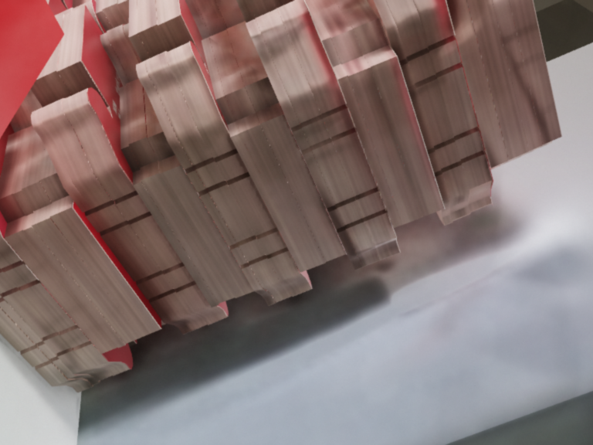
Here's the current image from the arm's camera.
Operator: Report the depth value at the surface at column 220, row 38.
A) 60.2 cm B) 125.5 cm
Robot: A
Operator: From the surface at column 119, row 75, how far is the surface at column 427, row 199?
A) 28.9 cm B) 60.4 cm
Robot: A
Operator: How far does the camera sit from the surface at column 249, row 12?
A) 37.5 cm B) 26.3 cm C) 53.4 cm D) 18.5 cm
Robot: C
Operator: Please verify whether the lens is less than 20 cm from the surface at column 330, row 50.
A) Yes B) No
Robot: B
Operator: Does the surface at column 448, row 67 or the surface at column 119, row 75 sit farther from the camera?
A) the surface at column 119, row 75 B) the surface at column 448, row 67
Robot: A
